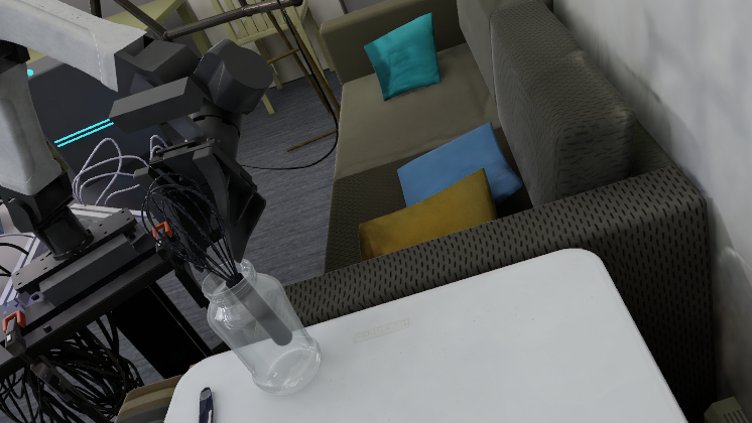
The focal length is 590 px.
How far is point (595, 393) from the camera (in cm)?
60.4
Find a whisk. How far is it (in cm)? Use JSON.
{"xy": [232, 279], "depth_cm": 65.3}
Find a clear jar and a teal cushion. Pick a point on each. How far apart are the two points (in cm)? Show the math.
Clear jar: pixel (233, 313), depth ~ 64.5 cm
Teal cushion: pixel (411, 53), depth ~ 195.8 cm
Gap in the image plane ~ 68.2 cm
Depth gap = 195.8 - 64.5 = 131.3 cm
Distance = sqrt(gap in the image plane**2 + depth gap**2) = sqrt(68.2**2 + 131.3**2) = 148.0 cm
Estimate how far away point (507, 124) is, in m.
1.356
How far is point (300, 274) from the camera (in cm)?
211.9
